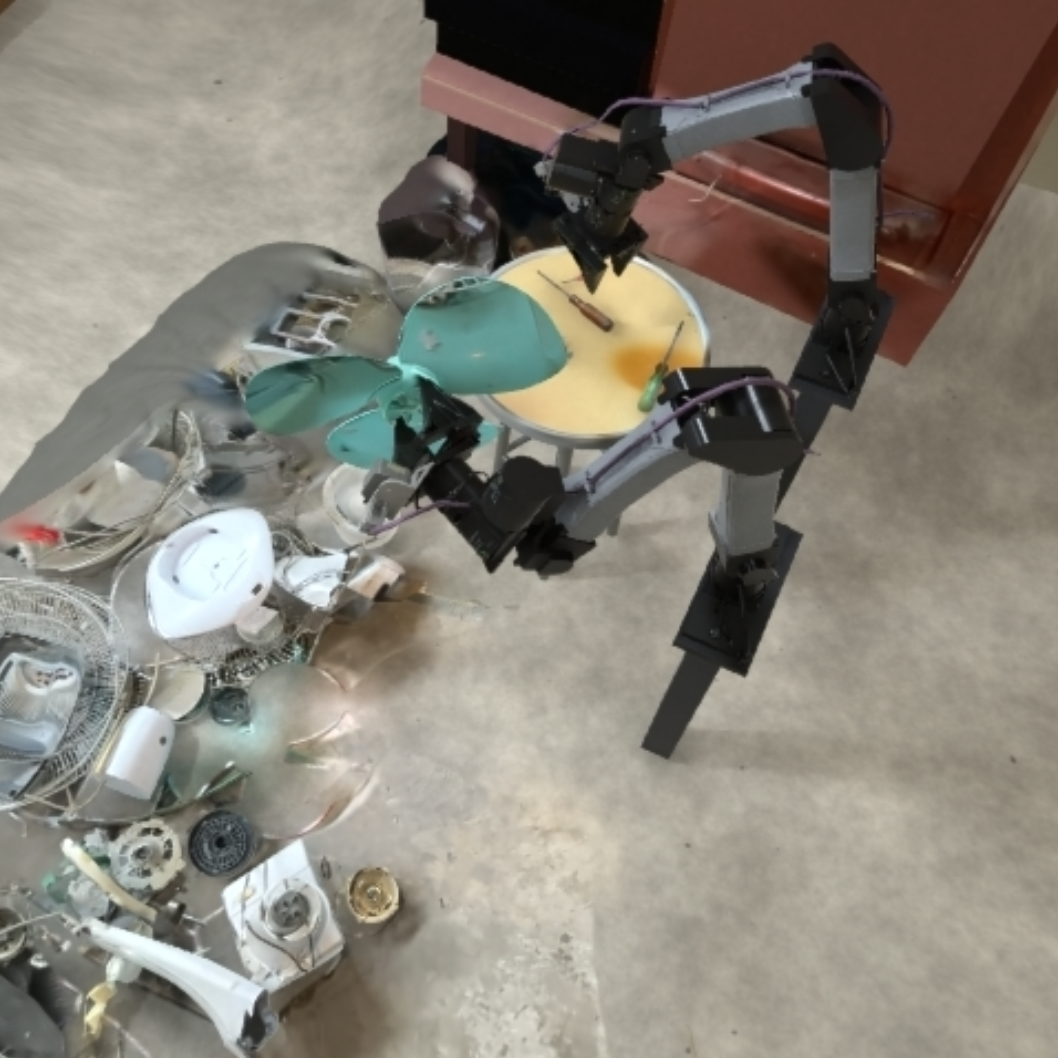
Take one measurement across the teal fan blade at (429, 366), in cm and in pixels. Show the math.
Physical size ≈ 33.1 cm
Endpoints: (283, 435), (546, 312)
Size in the image = √((546 − 283)² + (435 − 312)²) = 290 px
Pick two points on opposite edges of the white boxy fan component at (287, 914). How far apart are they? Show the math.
Physical size ≈ 15.9 cm
Endpoints: (234, 941), (327, 894)
Size in the image = √((327 − 234)² + (941 − 894)²) = 104 px
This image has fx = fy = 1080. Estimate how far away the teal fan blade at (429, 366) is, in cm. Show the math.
Distance = focal length × physical size ÷ size in the image = 1080 × 33.1 ÷ 290 = 123.3 cm
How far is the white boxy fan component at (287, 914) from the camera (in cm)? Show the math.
Distance = focal length × physical size ÷ size in the image = 1080 × 15.9 ÷ 104 = 165.1 cm
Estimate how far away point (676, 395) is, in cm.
105.4
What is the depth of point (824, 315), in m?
1.616
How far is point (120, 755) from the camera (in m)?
1.831
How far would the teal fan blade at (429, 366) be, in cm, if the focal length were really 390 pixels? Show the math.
Distance = focal length × physical size ÷ size in the image = 390 × 33.1 ÷ 290 = 44.5 cm
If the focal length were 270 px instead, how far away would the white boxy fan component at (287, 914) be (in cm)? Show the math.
Distance = focal length × physical size ÷ size in the image = 270 × 15.9 ÷ 104 = 41.3 cm
